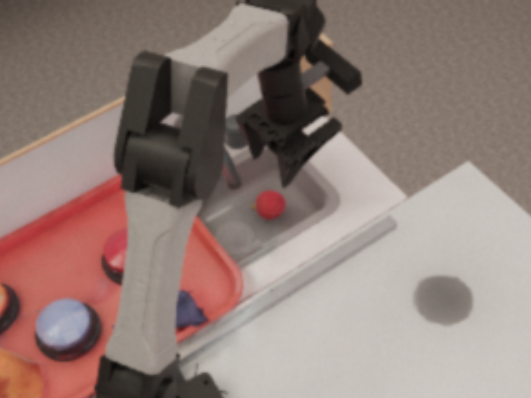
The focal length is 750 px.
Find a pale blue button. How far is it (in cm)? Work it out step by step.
Position in the image: (70, 328)
Edge pixels: (42, 354), (90, 306)
Apparent size = √((90 − 42)² + (354 − 306)²) = 68 px
True size ≈ 8.8 cm
Depth = focal length × true size ÷ apparent size = 750 × 8.8 ÷ 68 = 97.1 cm
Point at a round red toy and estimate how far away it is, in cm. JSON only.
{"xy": [277, 204], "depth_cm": 116.4}
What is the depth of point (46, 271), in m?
1.081
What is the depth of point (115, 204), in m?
1.141
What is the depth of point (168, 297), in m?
0.791
